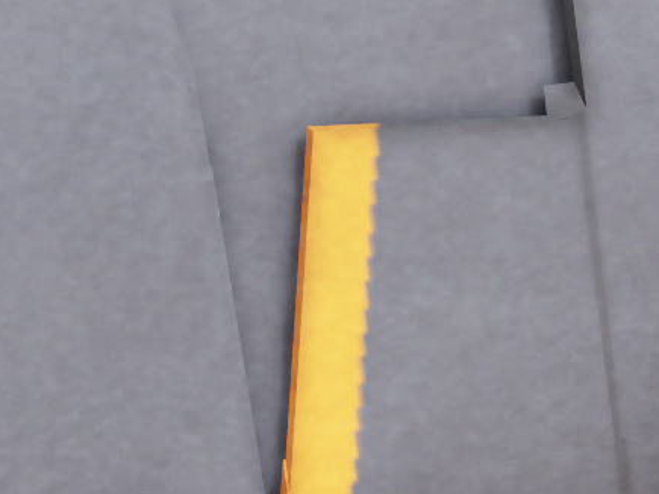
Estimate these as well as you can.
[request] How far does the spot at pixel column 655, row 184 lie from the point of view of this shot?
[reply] 21.0cm
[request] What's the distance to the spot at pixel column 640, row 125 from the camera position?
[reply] 20.9cm
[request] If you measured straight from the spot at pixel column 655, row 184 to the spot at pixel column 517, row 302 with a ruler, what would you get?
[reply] 3.7cm
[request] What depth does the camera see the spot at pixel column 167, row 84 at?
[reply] 20.2cm
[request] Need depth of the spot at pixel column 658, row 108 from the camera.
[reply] 20.9cm
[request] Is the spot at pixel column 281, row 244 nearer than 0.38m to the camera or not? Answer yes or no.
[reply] yes
